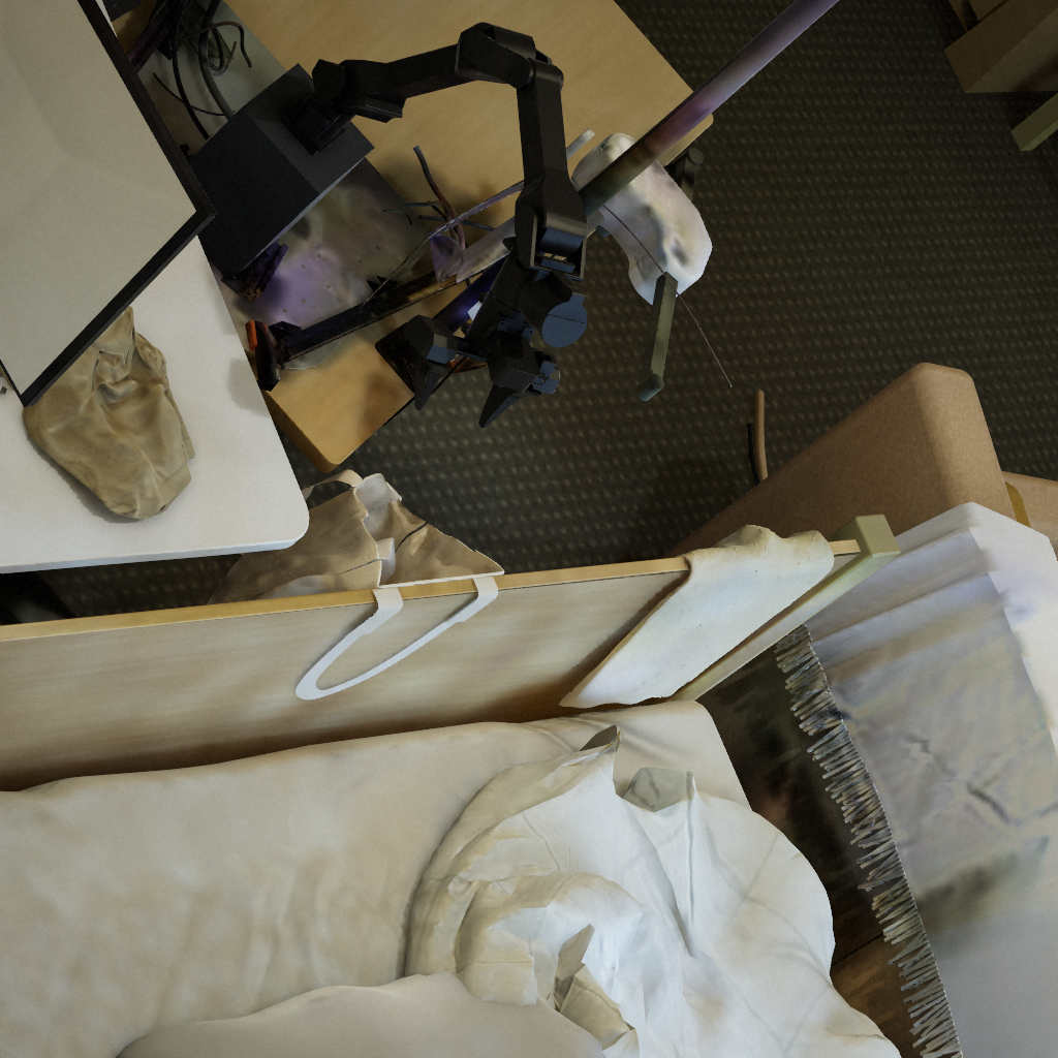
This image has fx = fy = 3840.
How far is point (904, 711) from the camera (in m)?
5.420
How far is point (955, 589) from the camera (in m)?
5.373
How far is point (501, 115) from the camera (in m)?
5.261
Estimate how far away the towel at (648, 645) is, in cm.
495.8
